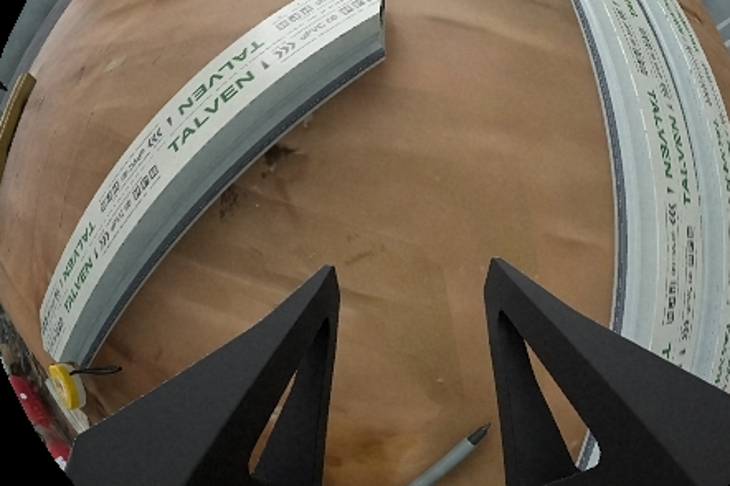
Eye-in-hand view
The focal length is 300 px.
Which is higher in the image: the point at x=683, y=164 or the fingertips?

the point at x=683, y=164

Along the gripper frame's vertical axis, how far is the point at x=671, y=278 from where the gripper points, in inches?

3.1 inches down

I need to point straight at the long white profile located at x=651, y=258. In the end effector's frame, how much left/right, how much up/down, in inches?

8.1 inches right, 2.8 inches down

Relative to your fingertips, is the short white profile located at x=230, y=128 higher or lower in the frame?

higher

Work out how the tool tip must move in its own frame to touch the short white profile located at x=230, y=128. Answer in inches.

5.4 inches left, 0.4 inches up, 5.6 inches forward

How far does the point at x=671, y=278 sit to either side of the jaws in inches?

8.9 inches right

